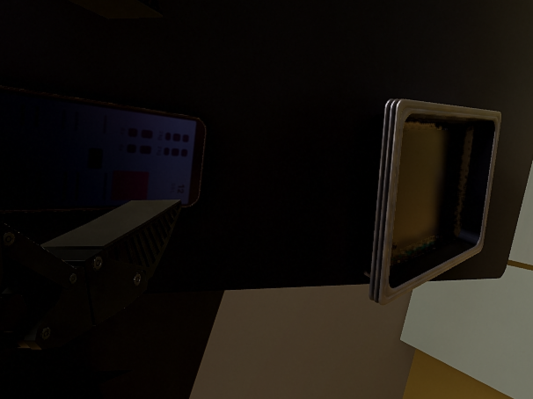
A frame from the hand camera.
tip-to-spot at pixel (64, 196) offset: left by 87mm / down by 56mm / forward by 32mm
jaw alignment to the spot at pixel (128, 133): left by 55mm / down by 15mm
jaw tips to the spot at pixel (372, 177) forward along the tool axis: 247mm
lateral correction for the spot at pixel (372, 177): right
